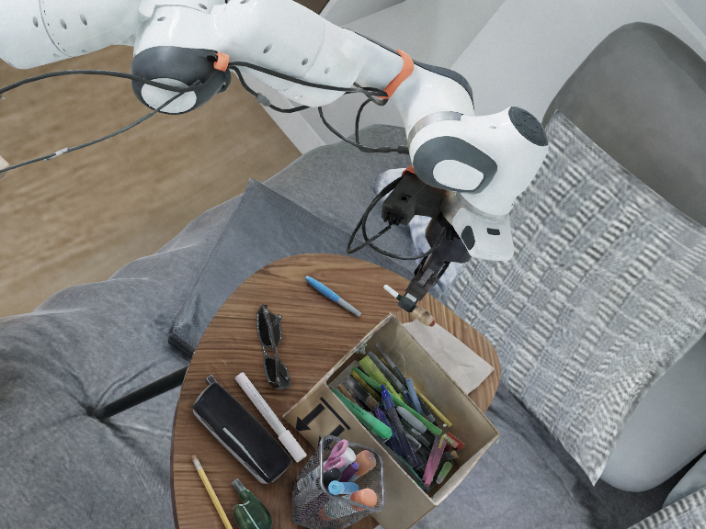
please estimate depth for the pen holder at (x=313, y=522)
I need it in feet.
about 9.9 ft
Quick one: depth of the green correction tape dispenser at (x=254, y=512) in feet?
about 9.8 ft
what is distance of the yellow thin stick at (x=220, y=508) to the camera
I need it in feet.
about 9.7 ft
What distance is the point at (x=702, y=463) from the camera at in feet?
about 13.4 ft
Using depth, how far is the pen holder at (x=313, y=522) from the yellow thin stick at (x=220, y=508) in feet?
about 0.4 ft
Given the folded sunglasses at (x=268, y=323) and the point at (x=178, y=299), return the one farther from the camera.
the point at (x=178, y=299)
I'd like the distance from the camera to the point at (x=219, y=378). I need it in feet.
about 10.1 ft
